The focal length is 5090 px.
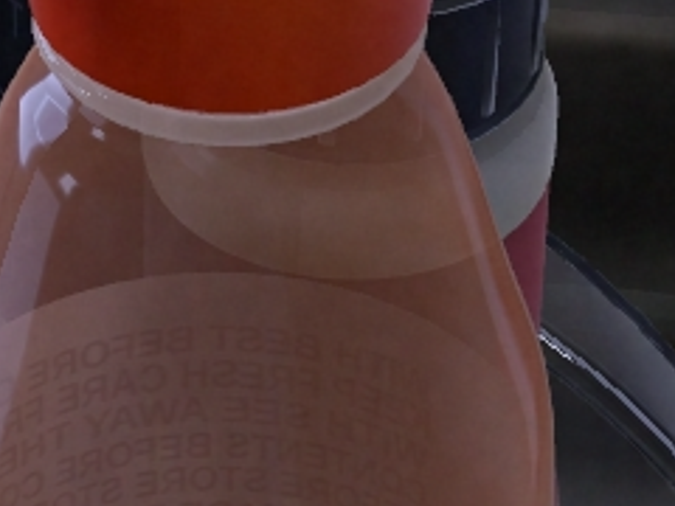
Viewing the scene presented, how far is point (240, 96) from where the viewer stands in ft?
1.299

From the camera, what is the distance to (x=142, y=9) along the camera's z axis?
1.288 ft

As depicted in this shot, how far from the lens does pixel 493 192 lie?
47.0 centimetres

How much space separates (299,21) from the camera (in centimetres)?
39.3

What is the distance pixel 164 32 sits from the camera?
39.3cm

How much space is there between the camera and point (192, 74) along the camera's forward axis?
1.296 ft

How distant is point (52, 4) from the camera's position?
15.76 inches

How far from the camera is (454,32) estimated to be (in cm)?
45.7
